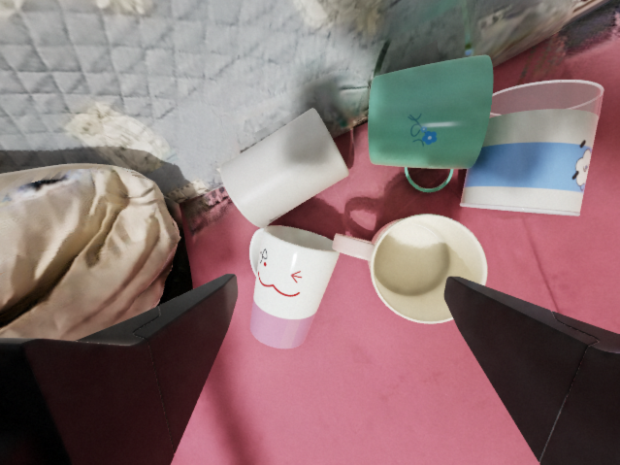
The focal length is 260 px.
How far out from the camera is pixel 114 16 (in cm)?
21.0

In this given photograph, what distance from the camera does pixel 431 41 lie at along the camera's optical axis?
0.772 feet

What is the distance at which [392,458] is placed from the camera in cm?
29.8

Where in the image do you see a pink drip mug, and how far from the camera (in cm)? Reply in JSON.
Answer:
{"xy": [401, 255], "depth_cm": 28.2}

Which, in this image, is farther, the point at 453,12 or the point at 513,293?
the point at 513,293

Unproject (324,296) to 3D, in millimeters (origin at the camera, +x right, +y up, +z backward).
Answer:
(17, -75, -311)

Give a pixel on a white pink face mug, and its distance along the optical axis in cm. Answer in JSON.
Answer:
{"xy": [298, 254], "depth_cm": 23.0}

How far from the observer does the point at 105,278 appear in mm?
249

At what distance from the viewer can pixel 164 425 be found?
0.216ft

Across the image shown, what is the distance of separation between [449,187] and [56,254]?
0.380 meters

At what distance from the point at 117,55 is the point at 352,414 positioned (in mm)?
438

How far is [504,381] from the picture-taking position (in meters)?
0.079

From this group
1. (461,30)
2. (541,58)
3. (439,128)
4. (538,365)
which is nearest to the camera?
(538,365)

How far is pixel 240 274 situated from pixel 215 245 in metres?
0.051

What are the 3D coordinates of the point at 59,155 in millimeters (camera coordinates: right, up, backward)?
(-306, 94, -322)

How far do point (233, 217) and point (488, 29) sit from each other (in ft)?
1.046

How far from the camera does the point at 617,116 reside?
22.7 centimetres

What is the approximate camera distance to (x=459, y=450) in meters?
0.280

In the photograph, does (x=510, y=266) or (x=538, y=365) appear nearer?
(x=538, y=365)
